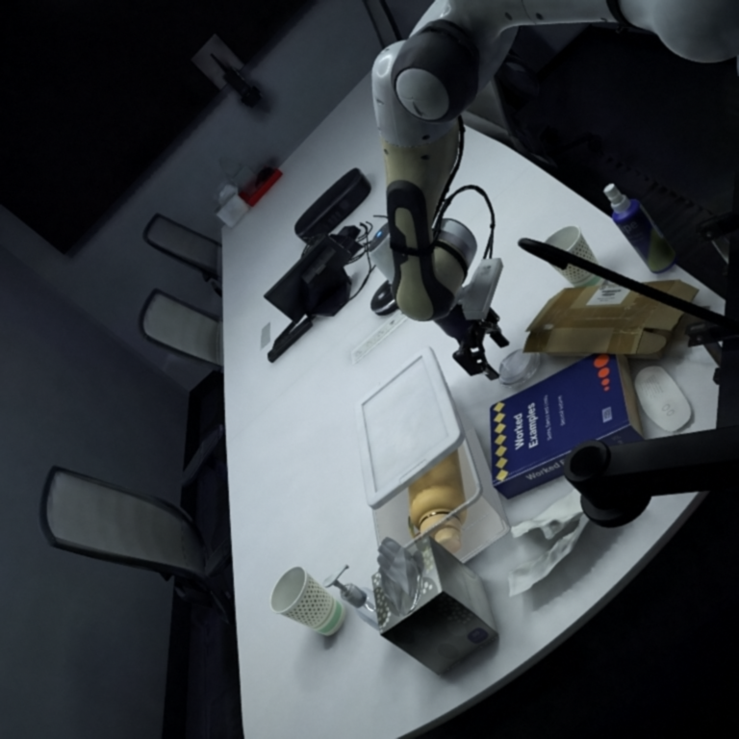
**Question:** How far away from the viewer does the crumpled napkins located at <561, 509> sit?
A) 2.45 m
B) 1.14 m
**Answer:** B

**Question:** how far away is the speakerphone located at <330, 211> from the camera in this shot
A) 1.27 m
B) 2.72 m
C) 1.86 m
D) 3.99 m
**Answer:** B

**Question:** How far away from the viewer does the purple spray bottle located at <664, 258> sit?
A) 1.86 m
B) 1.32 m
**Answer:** B

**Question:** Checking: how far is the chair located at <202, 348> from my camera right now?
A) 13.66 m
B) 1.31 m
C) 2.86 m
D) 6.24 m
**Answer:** C

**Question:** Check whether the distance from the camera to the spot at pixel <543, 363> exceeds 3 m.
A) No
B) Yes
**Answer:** A

